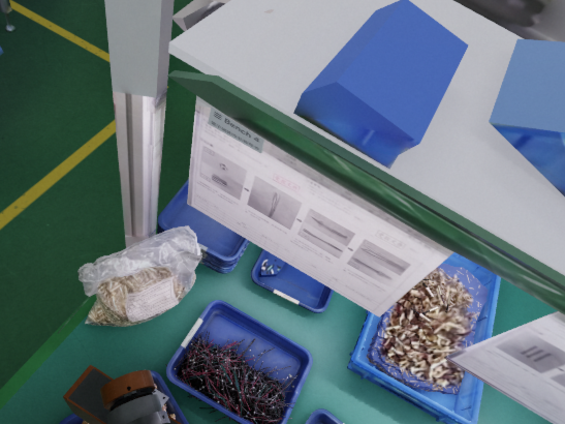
Operator: Quick one: depth of the spot at (407, 326)? Tell me briefly.
Robot: About 88.5 cm from the camera.
Operator: Quick one: depth of the spot at (372, 102)? Tell me briefly.
Robot: About 39.2 cm from the camera.
Operator: Quick one: depth of the spot at (271, 340)? Tell me briefly.
Robot: About 84.1 cm from the camera.
Operator: Quick one: depth of the spot at (474, 311)? Tell me briefly.
Robot: About 93.2 cm from the camera.
Operator: Quick one: depth of the spot at (214, 370)? Tell me briefly.
Robot: About 75.1 cm from the camera.
Operator: Quick one: depth of the spot at (476, 301)? Tell me briefly.
Robot: About 95.2 cm from the camera.
Operator: The spot at (94, 413) is less than 30 cm from camera, true? True or false?
Robot: false
Operator: Judging from the image, how far is the spot at (407, 326) from the spot at (94, 413)? Tell me briefly.
Robot: My estimate is 58.6 cm.
